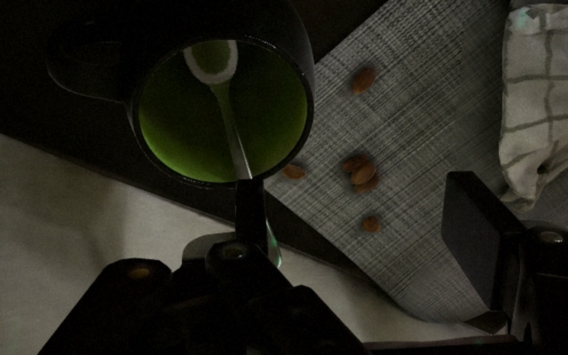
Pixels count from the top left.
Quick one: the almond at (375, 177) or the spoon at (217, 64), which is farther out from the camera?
almond

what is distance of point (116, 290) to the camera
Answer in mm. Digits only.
110

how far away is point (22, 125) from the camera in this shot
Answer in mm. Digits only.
396

